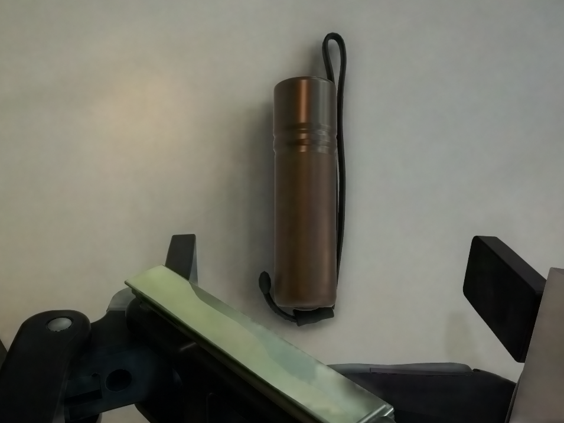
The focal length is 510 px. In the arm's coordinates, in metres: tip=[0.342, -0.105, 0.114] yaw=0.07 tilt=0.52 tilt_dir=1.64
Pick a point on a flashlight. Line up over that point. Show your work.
Flashlight: at (318, 233)
Going straight down, the gripper lands at: (317, 251)
Error right in the picture ≈ 0.000 m
Error up in the picture ≈ 0.007 m
Picture right, in the arm's axes = (cos(yaw), sin(yaw)) = (cos(0.07), sin(0.07)) = (0.998, 0.070)
Picture up, in the arm's axes = (-sin(yaw), cos(yaw)) = (-0.070, 0.998)
Move = error right * picture right + error up * picture up = 0.000 * (0.998, 0.070) + 0.007 * (-0.070, 0.998) = (0.000, 0.007) m
Target = tip + move = (0.342, -0.105) + (0.000, 0.007) = (0.342, -0.098) m
Distance to move = sqrt(0.000^2 + 0.007^2) = 0.007 m
Lined up before moving (within 0.02 m)? 0.007 < 0.02, so yes
